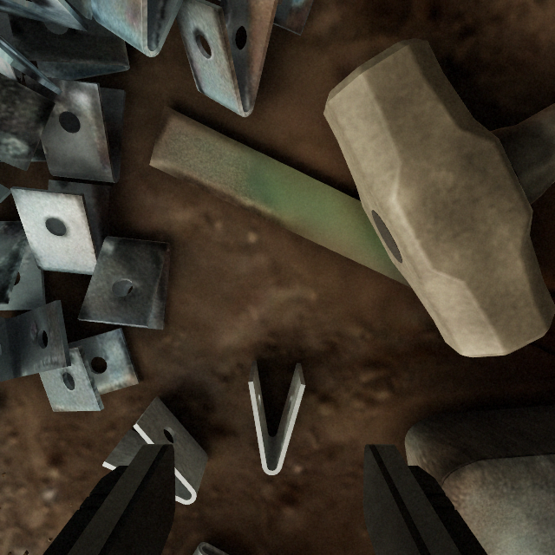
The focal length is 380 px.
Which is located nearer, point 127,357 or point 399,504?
point 399,504

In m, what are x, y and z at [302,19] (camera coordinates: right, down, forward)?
(0.011, -0.110, 0.162)

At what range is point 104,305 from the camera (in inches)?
6.31

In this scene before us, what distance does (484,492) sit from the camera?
148 mm

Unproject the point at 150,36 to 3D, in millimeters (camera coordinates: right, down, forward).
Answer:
(-46, -87, 137)

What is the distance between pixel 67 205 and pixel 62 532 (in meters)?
0.123

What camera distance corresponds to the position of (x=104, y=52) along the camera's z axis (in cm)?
16.2

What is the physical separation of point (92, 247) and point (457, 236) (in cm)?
14.8

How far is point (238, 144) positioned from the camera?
0.566ft

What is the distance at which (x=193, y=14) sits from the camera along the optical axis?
0.443ft

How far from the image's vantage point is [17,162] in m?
0.144

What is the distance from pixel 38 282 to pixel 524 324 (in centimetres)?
20.9

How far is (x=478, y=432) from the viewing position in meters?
0.171

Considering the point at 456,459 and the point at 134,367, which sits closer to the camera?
the point at 456,459

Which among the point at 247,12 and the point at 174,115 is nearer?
the point at 247,12

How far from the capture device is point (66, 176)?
17.3 centimetres

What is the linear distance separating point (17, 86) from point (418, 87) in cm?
14.2
